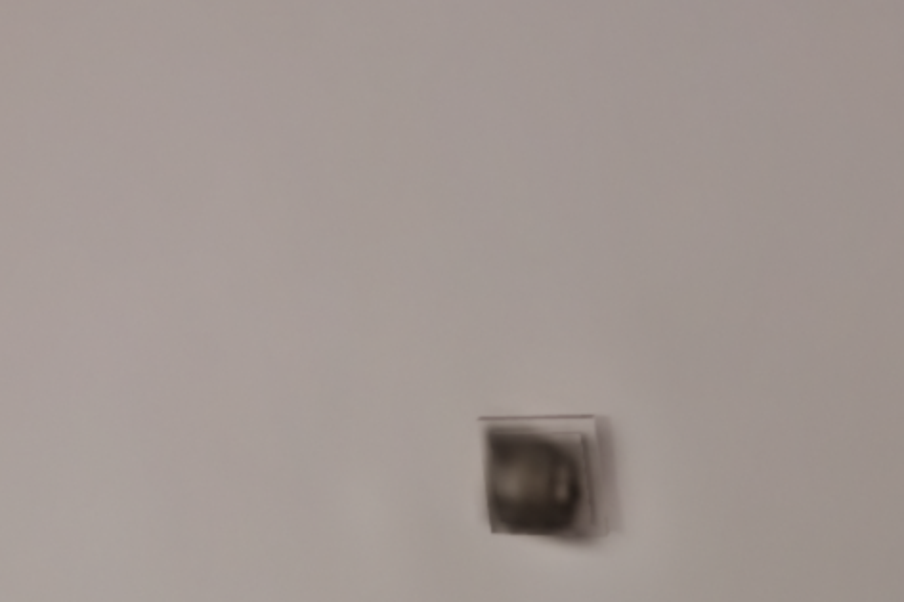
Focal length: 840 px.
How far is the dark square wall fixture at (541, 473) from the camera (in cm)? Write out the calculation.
Actual span ~ 8.7 cm
Edges: (535, 416), (549, 535)
Span in the image = sqrt((549 - 535)**2 + (535 - 416)**2) = 120 px
Depth = focal length * actual span / span in the image = 840 * 8.7 / 120 = 60.9 cm
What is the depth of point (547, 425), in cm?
60.3
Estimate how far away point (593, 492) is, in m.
0.597
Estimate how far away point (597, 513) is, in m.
0.597
